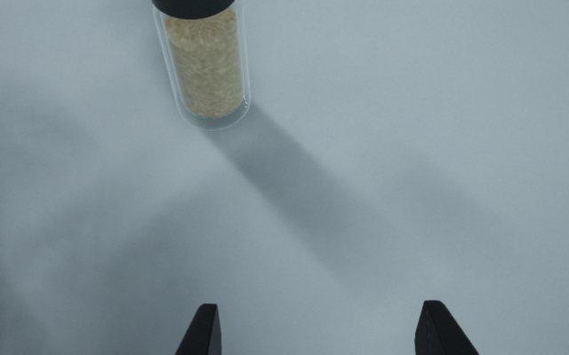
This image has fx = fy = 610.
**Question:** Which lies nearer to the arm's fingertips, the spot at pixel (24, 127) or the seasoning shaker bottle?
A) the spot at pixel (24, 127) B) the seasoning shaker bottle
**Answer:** B)

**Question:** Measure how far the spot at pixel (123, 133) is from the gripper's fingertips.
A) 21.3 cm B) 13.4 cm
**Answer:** A)

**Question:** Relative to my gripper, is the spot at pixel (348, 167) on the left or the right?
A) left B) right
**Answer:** B)

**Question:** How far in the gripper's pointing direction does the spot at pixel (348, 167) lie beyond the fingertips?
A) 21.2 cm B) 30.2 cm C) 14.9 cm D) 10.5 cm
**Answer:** C)

